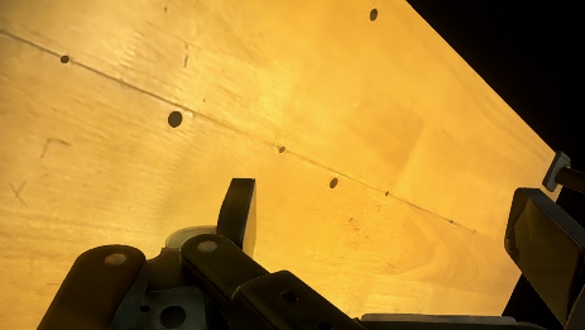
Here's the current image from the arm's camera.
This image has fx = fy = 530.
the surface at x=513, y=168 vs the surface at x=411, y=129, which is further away The surface at x=513, y=168
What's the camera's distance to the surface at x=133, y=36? 27.3 cm
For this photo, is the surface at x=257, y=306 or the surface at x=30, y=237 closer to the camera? The surface at x=257, y=306
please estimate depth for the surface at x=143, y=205 31.0 cm
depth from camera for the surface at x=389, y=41 41.1 cm
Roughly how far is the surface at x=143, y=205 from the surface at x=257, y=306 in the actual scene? 23.3 cm
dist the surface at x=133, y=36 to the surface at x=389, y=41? 21.1 cm
